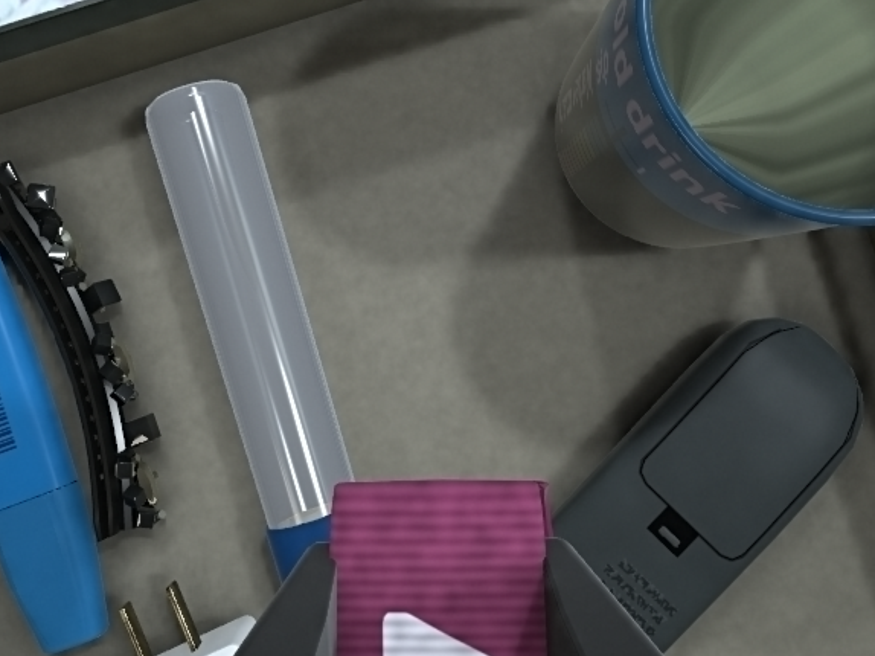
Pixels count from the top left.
Depth estimate for the dark grey rounded slab located at [801, 423], please. In mm, please.
~248 millimeters
The clear plastic tube located at [288, 446] — real length in mm?
~110 millimeters
Camera-to-black hair clip located at [116, 505] range in mm?
~256 millimeters
